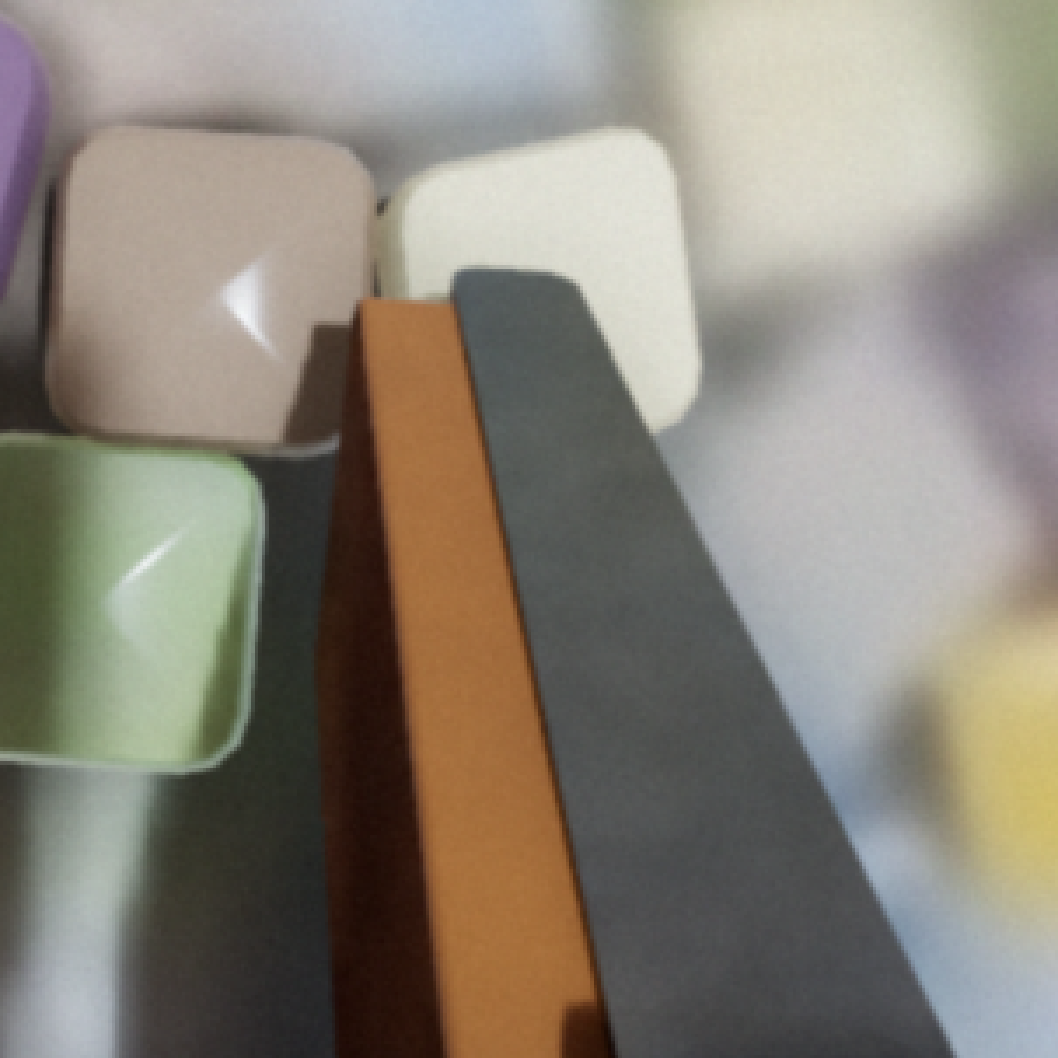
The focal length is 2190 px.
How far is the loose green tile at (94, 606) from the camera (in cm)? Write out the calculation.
True size ≈ 1.1 cm
Edges: (81, 764), (108, 443)
Size in the image = √((108 - 81)² + (764 - 443)²) = 322 px
Depth = focal length × true size / size in the image = 2190 × 1.1 / 322 = 7.5 cm
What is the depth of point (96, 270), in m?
0.074
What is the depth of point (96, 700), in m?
0.074
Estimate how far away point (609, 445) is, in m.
0.060
